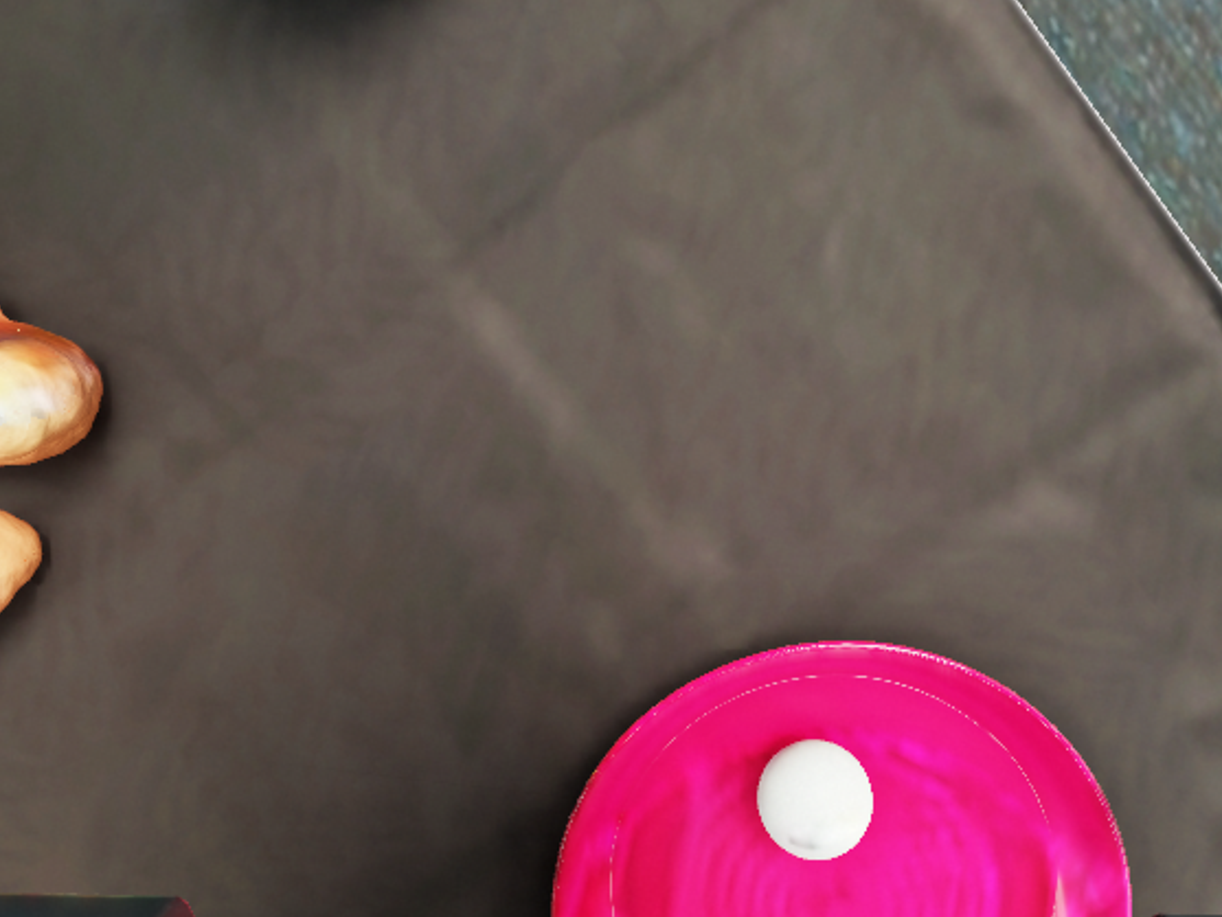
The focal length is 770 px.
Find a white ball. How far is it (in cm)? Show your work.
Location: (808, 810)
Endpoints: (772, 758), (856, 842)
Size in pixels = sqrt((856 - 772)**2 + (842 - 758)**2) = 119 px
True size ~ 3.5 cm
Depth = focal length * true size / size in pixels = 770 * 3.5 / 119 = 22.6 cm
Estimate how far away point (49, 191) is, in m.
0.246
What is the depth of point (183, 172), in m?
0.245
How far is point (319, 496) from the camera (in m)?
0.257
